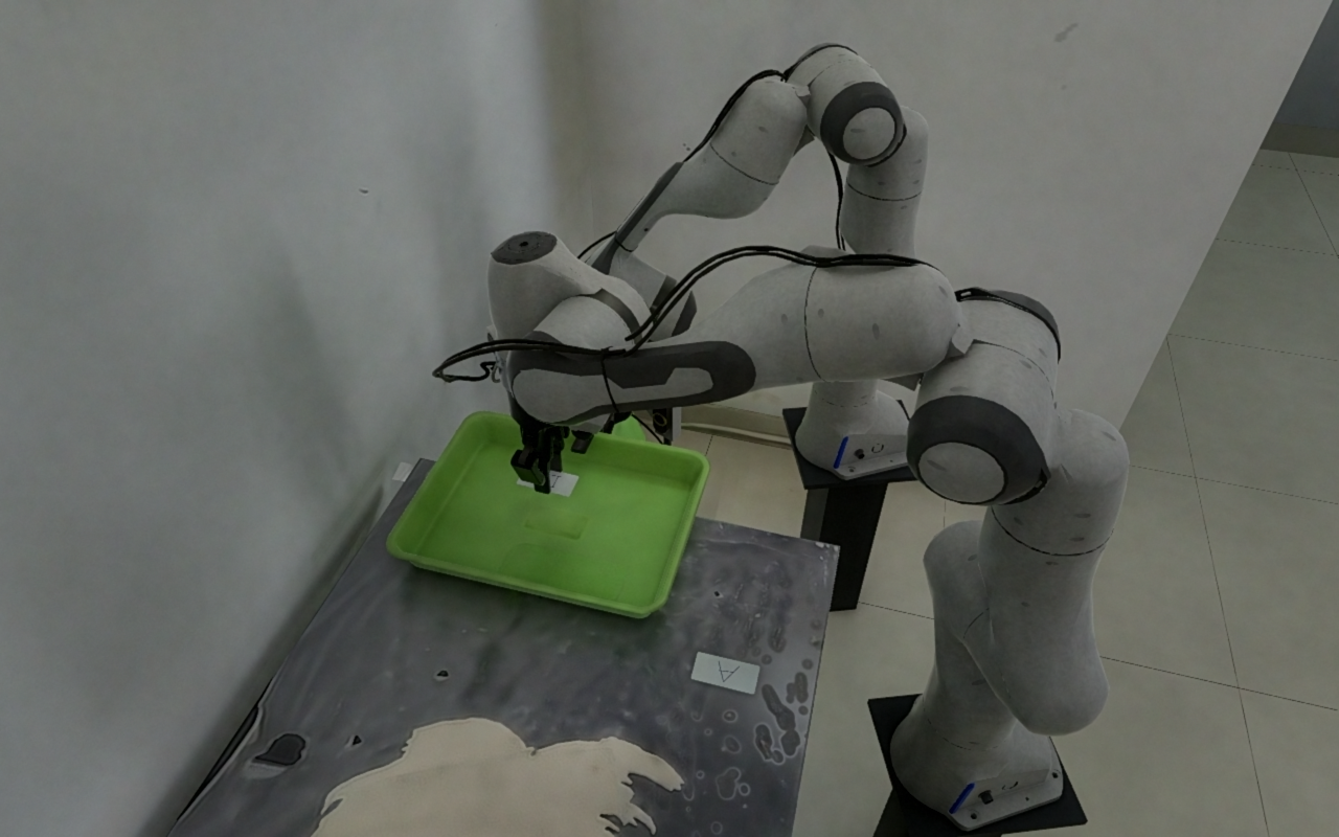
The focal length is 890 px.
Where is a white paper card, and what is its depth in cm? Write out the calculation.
Position in the image: (739, 672)
Endpoints: (694, 664), (757, 680)
Size in pixels = √((757 - 694)² + (680 - 664)²) = 65 px
Real size ≈ 7.4 cm
Depth = focal length × real size / size in pixels = 890 × 7.4 / 65 = 101.3 cm
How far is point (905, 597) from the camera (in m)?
1.96
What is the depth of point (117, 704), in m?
0.84
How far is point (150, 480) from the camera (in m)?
0.83
